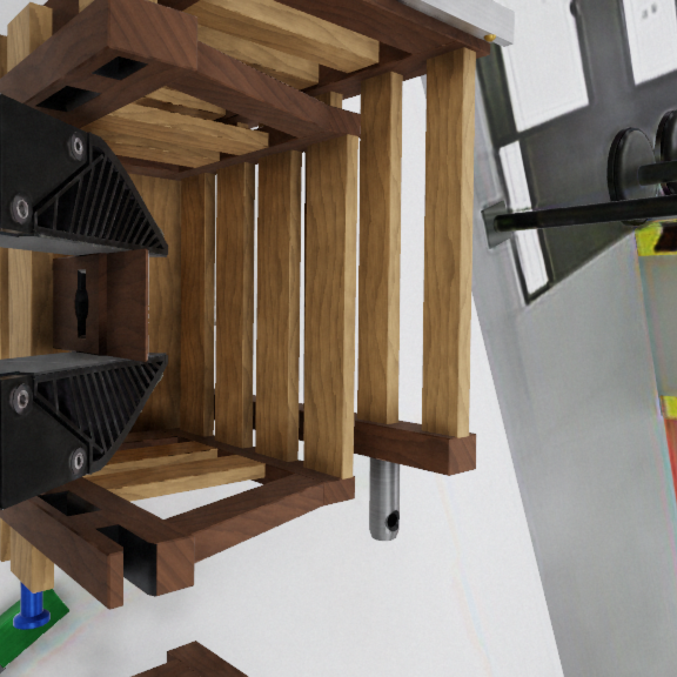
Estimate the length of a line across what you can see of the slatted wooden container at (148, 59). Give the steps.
Physical size ≈ 12.9 cm
Edges: (151, 595), (161, 4)
Size in the image = √((161 - 151)² + (595 - 4)²) = 591 px
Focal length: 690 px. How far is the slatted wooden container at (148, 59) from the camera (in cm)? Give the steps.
Distance = focal length × physical size / size in the image = 690 × 12.9 / 591 = 15.1 cm
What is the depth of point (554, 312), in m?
2.038
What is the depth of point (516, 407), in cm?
192.5
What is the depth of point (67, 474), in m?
0.144
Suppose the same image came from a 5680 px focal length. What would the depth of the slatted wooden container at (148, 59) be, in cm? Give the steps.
Distance = focal length × physical size / size in the image = 5680 × 12.9 / 591 = 124.0 cm
